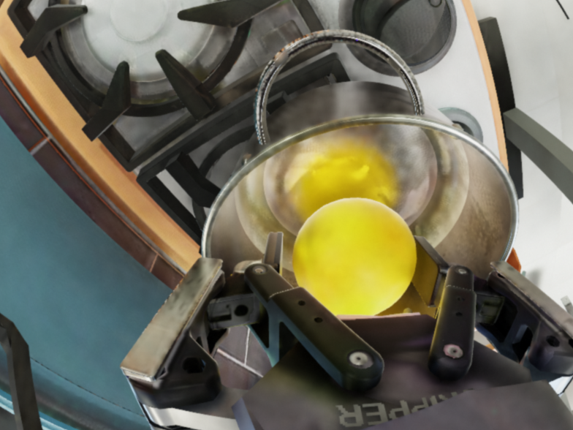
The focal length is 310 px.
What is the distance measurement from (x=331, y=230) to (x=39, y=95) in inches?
8.60

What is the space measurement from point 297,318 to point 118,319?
0.410 feet

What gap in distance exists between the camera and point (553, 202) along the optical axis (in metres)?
0.887

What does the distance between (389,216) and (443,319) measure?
6.5 centimetres

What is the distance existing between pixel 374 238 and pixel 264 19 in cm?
11.3

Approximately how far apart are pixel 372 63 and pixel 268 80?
0.085 m

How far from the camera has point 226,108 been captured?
15.9 centimetres

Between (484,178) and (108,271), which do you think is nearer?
(484,178)

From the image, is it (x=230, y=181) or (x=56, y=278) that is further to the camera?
(x=56, y=278)

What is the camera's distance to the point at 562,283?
4.044ft

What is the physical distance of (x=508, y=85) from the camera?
2.018 ft

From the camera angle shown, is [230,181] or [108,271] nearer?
[230,181]

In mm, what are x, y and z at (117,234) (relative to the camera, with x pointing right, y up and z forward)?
(-130, -15, 215)

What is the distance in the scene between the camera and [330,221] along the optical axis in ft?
0.442

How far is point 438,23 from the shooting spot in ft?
0.338

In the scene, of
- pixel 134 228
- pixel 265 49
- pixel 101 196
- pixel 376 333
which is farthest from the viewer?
pixel 134 228

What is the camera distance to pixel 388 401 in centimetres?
6.1

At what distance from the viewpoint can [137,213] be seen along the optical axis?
22.8 cm

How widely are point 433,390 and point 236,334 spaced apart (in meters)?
0.260

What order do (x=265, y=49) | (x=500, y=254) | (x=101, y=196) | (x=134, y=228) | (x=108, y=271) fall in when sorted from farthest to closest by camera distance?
(x=134, y=228)
(x=101, y=196)
(x=108, y=271)
(x=265, y=49)
(x=500, y=254)

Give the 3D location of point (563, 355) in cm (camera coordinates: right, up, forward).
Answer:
(8.3, -4.4, 6.1)

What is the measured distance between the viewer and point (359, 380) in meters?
0.062

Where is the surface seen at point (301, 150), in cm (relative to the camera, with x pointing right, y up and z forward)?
(0.7, 3.2, 15.0)
